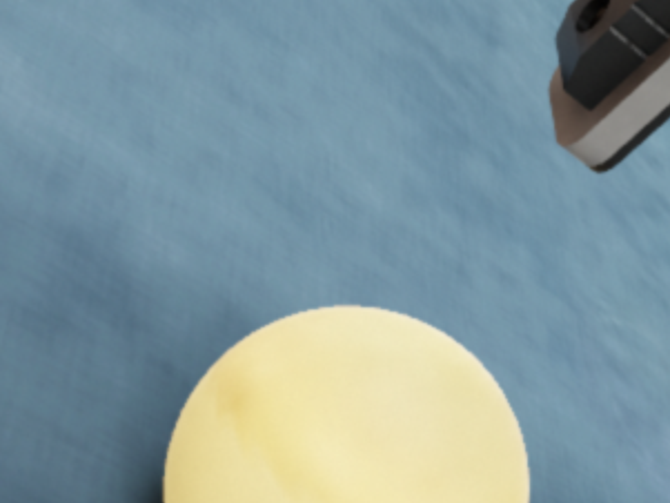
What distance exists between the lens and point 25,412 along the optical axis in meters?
0.265

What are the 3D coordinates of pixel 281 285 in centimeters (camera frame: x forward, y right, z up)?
(34.5, -1.2, -0.8)

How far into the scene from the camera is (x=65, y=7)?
1.190ft

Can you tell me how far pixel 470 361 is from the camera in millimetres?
250

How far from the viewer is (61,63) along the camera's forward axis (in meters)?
0.346

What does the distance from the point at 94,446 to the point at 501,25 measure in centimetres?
33.4

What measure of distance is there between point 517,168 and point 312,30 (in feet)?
0.279

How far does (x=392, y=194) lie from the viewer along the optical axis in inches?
16.23

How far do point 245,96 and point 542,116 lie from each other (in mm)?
168

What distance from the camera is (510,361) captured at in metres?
0.395

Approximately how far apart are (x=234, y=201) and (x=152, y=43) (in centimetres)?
5.1

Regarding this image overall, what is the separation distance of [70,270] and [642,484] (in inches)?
7.09

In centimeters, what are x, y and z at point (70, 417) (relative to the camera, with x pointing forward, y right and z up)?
(27.2, -4.8, -3.0)

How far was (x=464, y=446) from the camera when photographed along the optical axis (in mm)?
234

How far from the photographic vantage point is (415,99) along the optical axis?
0.464 meters

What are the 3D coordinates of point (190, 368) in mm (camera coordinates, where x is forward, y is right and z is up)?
(303, -29, -24)

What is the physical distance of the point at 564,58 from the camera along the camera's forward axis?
0.649 ft
